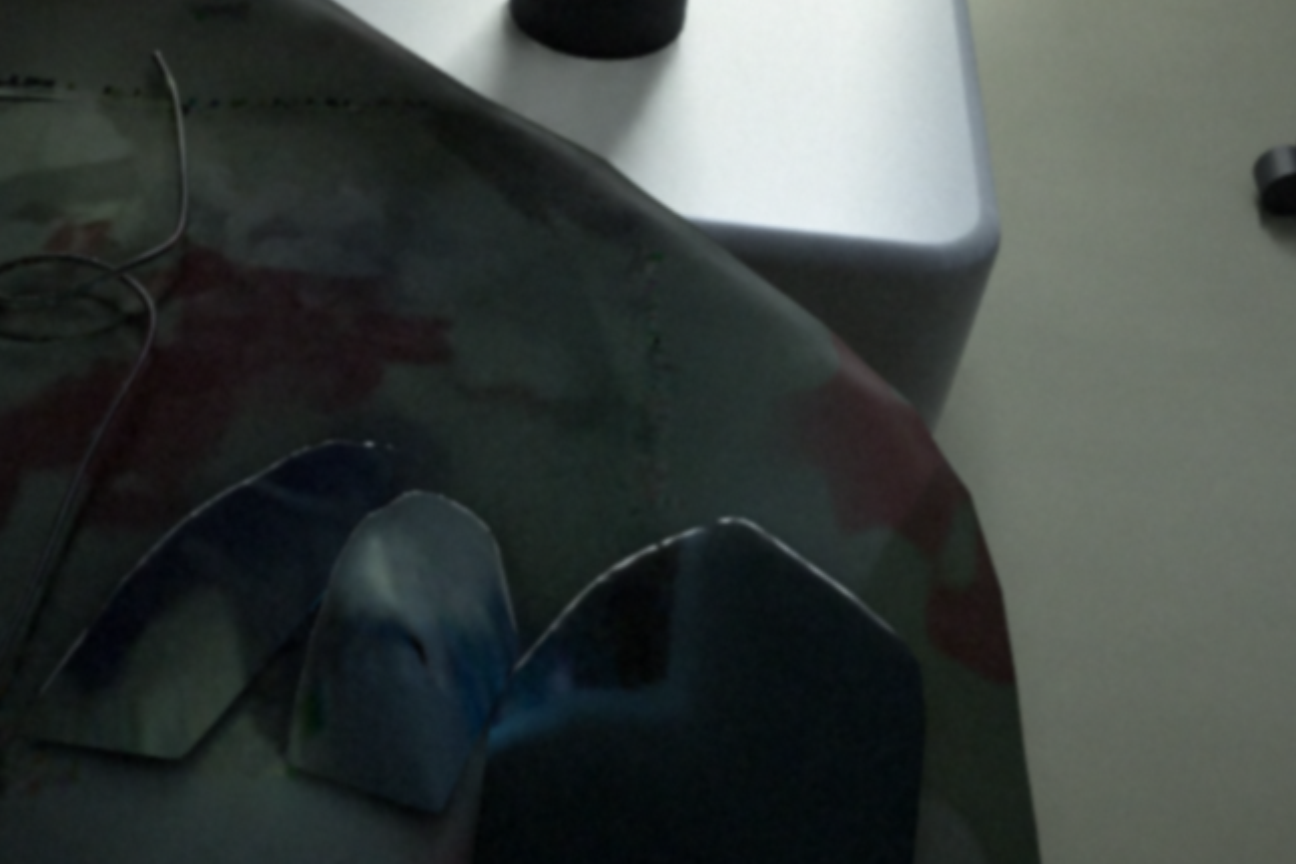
Depth reading at the dark flat panel near (665,734)? A rough figure will do.
Answer:
Looks like 48 cm.
I'm about to grab the pale flat rounded panel near (404,714). How wide is it? A rough figure will do.
Answer:
Roughly 6 cm.
Tell me the distance between the black office chair near (1282,187) and the flat pointed panel near (173,670). A rough figure will do.
Answer:
Approximately 124 cm.
